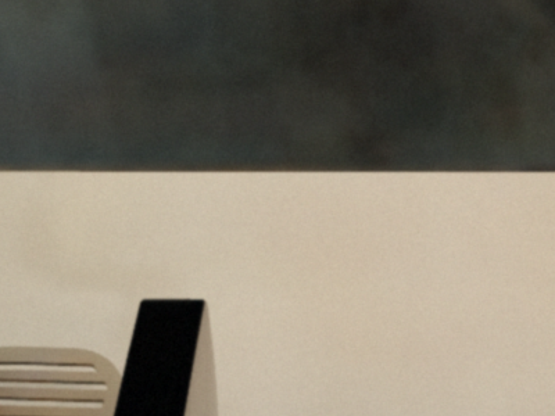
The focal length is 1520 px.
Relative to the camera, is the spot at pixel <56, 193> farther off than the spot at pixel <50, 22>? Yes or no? yes
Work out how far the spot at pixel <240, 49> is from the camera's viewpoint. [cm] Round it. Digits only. 19
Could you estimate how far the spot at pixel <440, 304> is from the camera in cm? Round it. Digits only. 81
